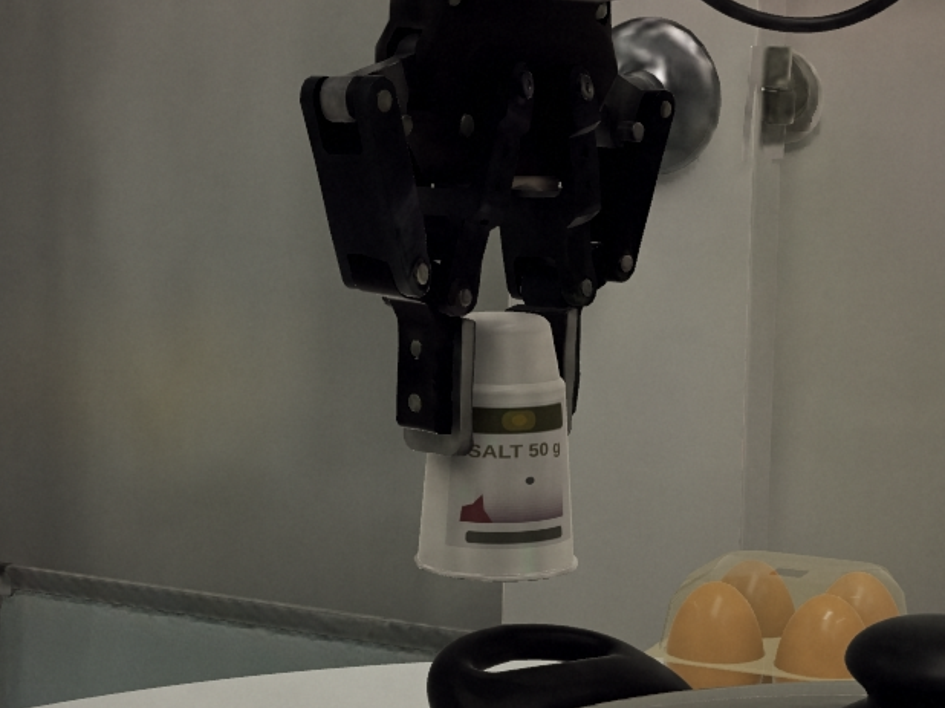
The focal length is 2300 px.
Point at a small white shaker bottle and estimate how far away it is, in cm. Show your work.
Pixel: (503, 490)
Opposite edges: (496, 311), (496, 582)
Size in the image = 582 - 311 = 271 px
Real size ≈ 7.3 cm
Distance from the camera = focal length · real size / size in the image = 2300 · 7.3 / 271 = 62.0 cm
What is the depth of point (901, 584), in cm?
152.0
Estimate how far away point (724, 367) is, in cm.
134.9
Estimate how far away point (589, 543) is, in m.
1.407
